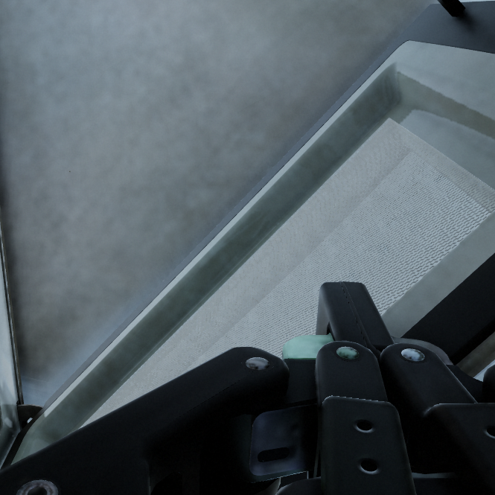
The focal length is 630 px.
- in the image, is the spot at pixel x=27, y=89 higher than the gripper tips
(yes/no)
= Yes.
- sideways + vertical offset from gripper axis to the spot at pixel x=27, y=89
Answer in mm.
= left: 169 and up: 35
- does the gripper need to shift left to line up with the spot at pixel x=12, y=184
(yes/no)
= Yes.
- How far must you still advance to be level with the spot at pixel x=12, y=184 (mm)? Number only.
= 278
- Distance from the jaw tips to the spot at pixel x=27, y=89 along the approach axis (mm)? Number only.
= 277
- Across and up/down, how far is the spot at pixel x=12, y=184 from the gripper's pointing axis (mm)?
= left: 186 and down: 32
